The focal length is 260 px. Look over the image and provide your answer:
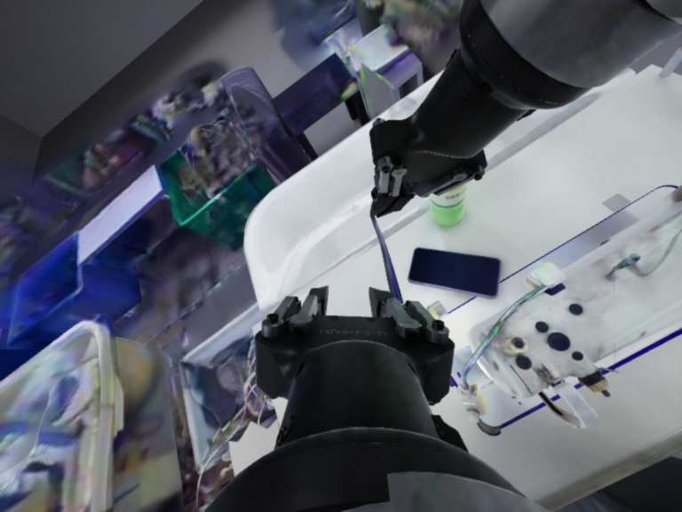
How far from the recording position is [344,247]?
0.890m

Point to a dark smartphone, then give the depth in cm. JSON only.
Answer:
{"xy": [443, 276], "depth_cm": 51.2}

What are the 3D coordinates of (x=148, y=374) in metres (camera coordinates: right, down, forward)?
(-0.728, 0.449, 0.965)

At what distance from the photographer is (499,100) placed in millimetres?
119

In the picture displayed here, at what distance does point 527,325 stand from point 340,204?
0.725 metres

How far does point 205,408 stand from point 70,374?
1.570 ft

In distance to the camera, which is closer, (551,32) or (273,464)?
(273,464)

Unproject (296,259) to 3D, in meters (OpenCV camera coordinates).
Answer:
(-0.154, 0.011, 0.877)

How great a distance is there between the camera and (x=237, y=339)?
102.5cm

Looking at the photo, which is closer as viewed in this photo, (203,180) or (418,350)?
(418,350)

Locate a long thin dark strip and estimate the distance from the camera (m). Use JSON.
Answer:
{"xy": [395, 285], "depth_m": 0.252}

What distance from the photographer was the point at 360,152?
2.632 feet

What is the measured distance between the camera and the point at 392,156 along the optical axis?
173mm

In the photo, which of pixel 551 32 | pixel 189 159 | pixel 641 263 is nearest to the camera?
pixel 551 32

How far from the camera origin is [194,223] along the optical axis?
147.9cm

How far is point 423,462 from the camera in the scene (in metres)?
0.037

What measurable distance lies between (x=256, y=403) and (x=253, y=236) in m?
0.580

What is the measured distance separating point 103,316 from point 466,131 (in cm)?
120.7

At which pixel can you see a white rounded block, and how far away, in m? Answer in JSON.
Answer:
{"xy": [539, 284], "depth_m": 0.266}

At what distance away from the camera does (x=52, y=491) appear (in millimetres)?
735
